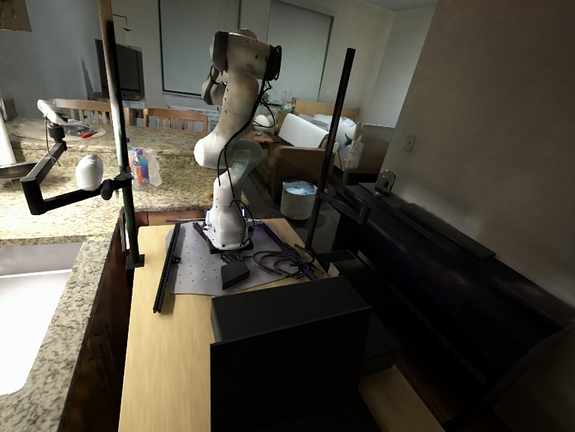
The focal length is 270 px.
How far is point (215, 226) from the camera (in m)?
1.084
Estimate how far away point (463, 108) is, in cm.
169.8
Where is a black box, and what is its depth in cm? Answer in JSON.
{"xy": [236, 271], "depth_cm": 96.7}
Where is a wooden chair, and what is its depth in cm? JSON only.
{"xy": [166, 111], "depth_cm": 210.3}
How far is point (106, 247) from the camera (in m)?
0.953
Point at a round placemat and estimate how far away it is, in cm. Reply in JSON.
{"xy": [28, 128], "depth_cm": 149.6}
